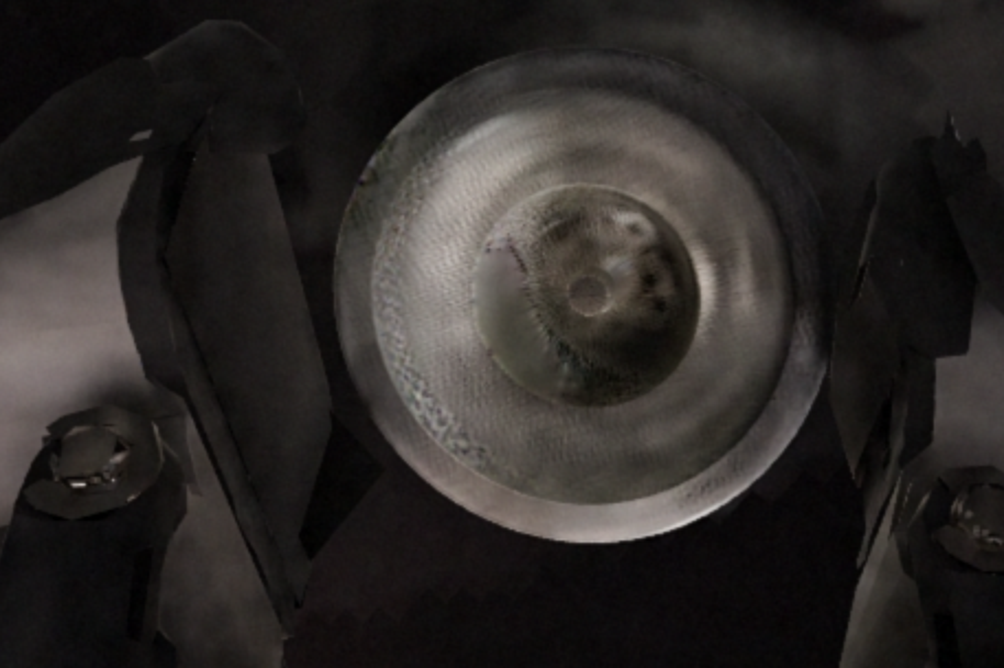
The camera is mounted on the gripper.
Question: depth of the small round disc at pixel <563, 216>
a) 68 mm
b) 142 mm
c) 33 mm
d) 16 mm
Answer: b) 142 mm

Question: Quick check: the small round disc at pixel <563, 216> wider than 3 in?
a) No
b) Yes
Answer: a) No

